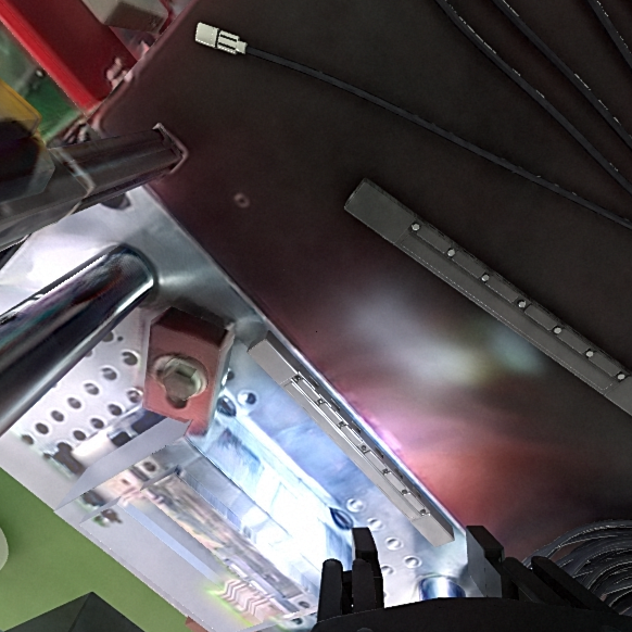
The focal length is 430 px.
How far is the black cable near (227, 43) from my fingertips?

Around 23.9 cm to the black cable near (227, 43).

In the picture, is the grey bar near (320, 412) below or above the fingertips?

In the picture, the grey bar near (320, 412) is above the fingertips.

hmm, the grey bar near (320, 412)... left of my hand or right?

Left, judging by the image.

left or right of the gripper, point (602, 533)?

Right, judging by the image.

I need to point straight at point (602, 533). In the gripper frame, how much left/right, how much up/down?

The alignment correction needed for point (602, 533) in gripper coordinates is 15.1 cm to the right and 4.6 cm down.

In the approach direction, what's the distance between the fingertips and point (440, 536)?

About 15.9 cm along the axis.

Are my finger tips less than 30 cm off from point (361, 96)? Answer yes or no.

yes

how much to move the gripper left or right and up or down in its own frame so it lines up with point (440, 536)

Move 5.5 cm to the right and 6.4 cm down.

